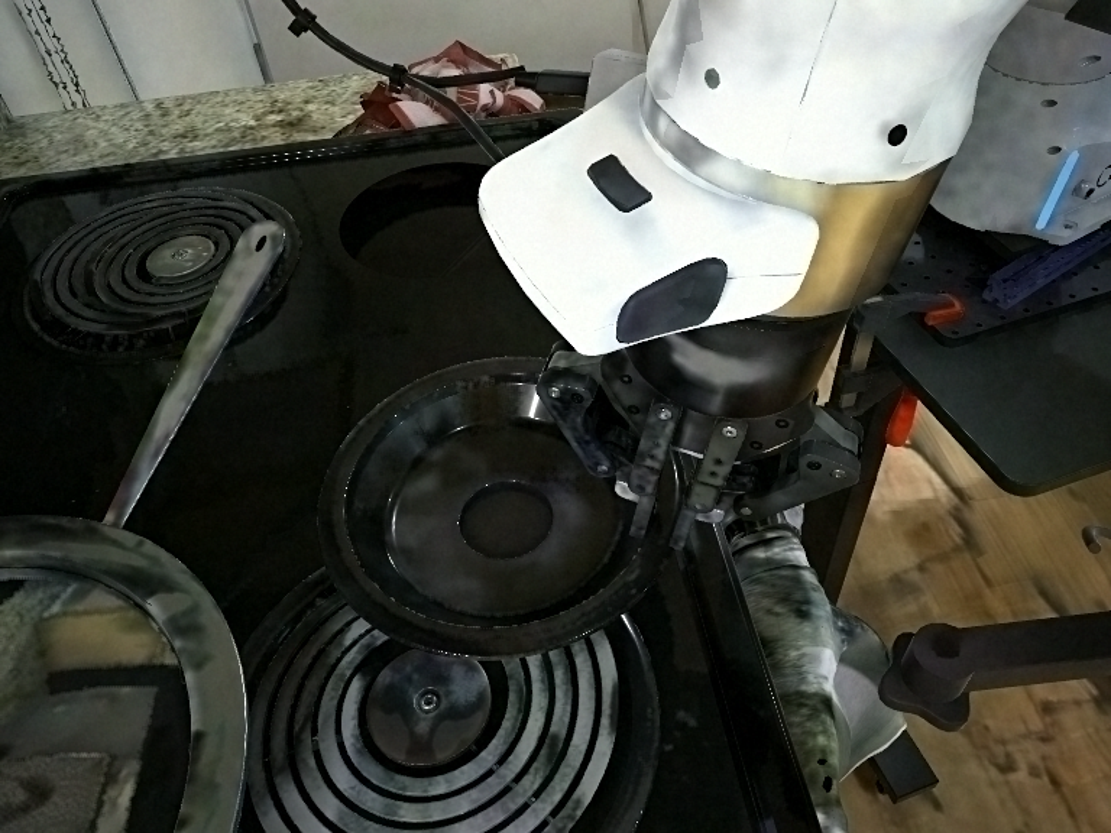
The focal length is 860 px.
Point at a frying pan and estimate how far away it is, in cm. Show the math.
Pixel: (237, 292)
Edge pixels: (119, 527), (272, 221)
Span in pixels = sqrt((272 - 119)**2 + (527 - 221)**2) = 342 px
Actual span ~ 20.5 cm
Depth = focal length * actual span / span in pixels = 860 * 20.5 / 342 = 51.5 cm
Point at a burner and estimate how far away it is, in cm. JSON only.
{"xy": [449, 713], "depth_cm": 42.4}
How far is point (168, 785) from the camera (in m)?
0.37
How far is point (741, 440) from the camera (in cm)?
32.4
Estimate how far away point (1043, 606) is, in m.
1.45
